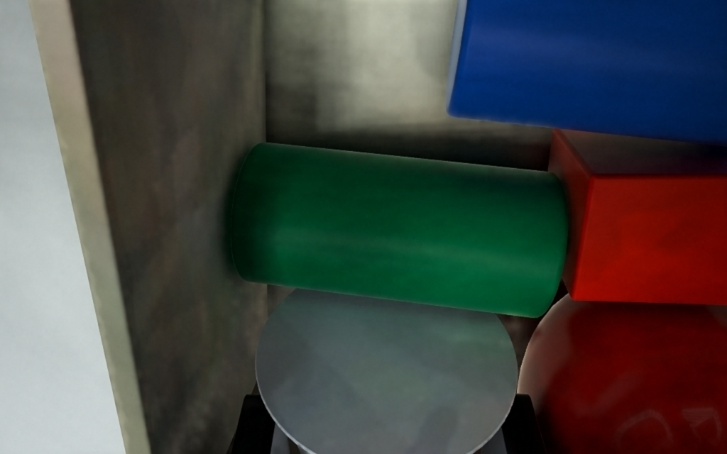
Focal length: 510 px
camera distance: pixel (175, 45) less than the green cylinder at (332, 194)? yes
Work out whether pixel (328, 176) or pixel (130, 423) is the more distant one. pixel (328, 176)
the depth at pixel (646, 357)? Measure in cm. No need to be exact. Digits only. 9
